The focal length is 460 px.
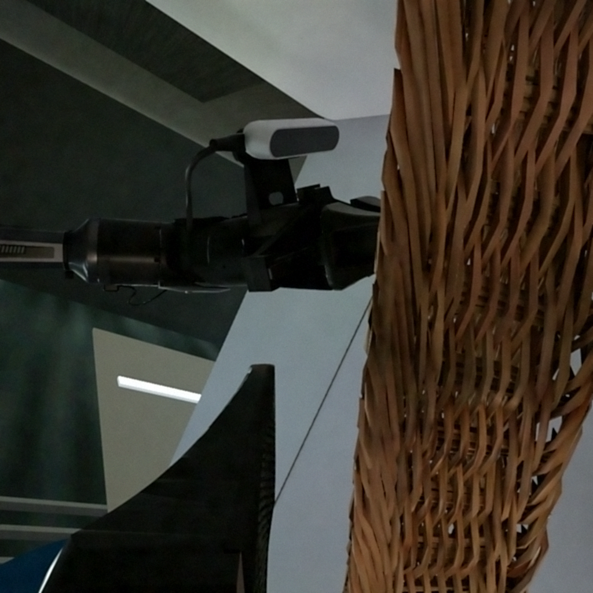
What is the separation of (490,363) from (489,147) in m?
0.06

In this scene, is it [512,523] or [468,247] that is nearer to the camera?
[468,247]

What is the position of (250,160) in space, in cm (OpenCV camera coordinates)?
(-3.2, -9.5, 31.9)

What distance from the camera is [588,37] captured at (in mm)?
96

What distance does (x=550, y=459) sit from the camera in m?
0.14

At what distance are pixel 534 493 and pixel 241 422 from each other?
0.12 m

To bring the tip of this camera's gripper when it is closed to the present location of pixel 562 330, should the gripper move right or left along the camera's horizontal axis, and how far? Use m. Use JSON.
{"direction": "right", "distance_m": 0.030}

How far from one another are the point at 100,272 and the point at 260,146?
175 millimetres

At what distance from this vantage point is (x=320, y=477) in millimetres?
624

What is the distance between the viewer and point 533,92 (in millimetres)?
100

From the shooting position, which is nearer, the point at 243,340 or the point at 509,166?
the point at 509,166

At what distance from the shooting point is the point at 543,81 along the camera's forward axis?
0.317 ft

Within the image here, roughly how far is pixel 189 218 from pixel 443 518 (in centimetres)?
28.8

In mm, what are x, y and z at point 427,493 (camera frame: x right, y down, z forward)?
(42, 63, 147)

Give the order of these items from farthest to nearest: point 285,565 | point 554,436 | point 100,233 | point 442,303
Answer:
point 285,565 → point 100,233 → point 554,436 → point 442,303

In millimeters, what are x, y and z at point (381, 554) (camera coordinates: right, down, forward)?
(28, 85, 151)

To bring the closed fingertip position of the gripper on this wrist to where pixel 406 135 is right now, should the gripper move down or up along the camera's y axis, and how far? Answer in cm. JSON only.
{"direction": "up", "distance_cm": 6.0}

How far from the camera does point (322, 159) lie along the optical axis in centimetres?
92.2

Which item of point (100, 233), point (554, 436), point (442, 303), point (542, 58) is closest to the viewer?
point (542, 58)

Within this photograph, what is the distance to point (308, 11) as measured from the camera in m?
0.57

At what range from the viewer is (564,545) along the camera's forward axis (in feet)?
1.20

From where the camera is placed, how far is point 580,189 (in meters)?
0.11

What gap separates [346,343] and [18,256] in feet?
1.44

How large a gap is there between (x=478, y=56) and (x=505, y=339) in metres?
0.07

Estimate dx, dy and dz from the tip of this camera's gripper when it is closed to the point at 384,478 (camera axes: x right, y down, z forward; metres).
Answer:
(-0.017, 0.029, 0.012)

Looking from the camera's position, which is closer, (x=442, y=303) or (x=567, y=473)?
(x=442, y=303)

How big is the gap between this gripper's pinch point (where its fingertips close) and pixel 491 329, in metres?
0.02
